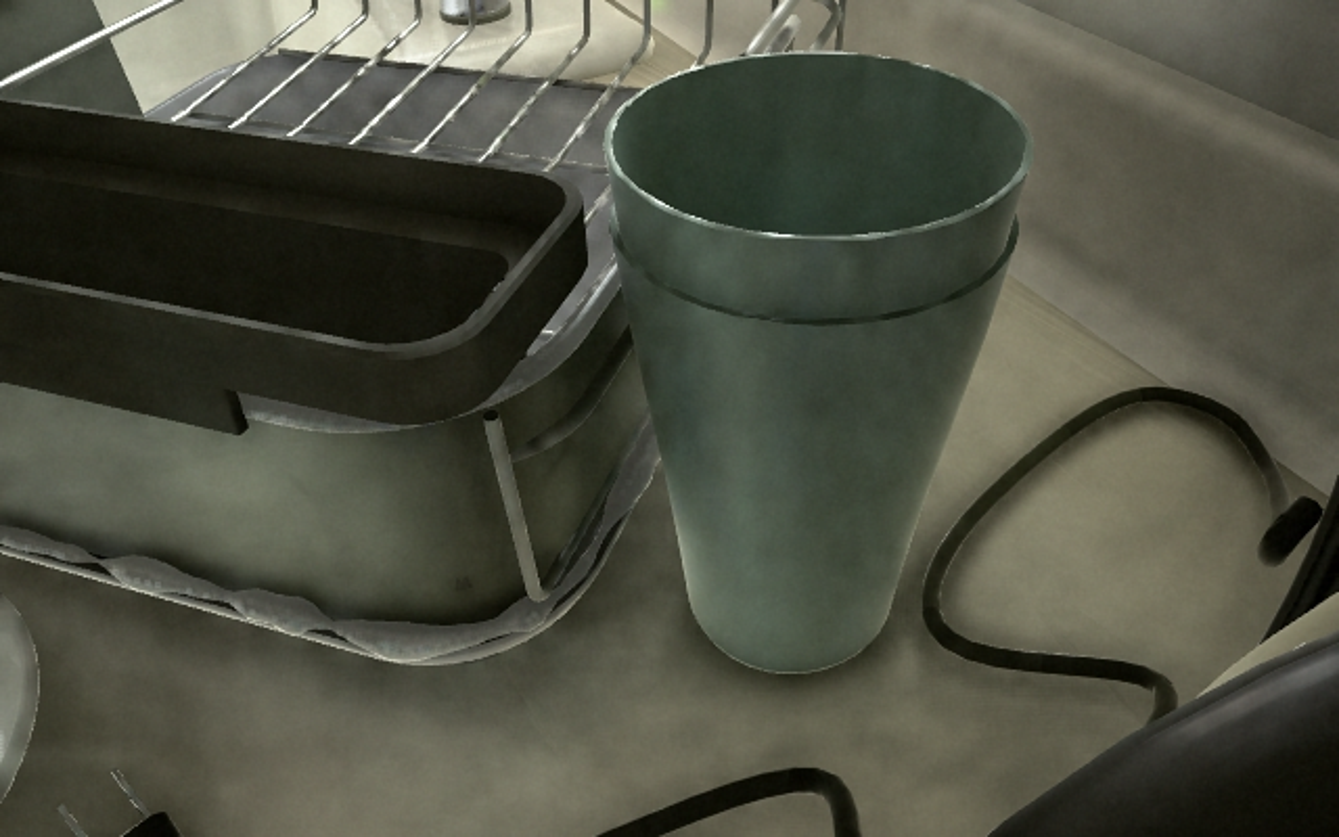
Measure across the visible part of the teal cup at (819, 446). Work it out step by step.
Physical size ≈ 15.6 cm
Endpoints: (819, 52), (819, 669)
Size in the image = 669 - 52 = 617 px
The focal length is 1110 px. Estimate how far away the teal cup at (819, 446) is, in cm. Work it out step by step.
Distance from the camera = focal length · physical size / size in the image = 1110 · 15.6 / 617 = 28.1 cm
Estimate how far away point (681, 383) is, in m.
0.238
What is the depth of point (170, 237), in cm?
28.1
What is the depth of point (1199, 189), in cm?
38.2
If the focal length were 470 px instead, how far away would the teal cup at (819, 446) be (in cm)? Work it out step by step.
Distance from the camera = focal length · physical size / size in the image = 470 · 15.6 / 617 = 11.9 cm
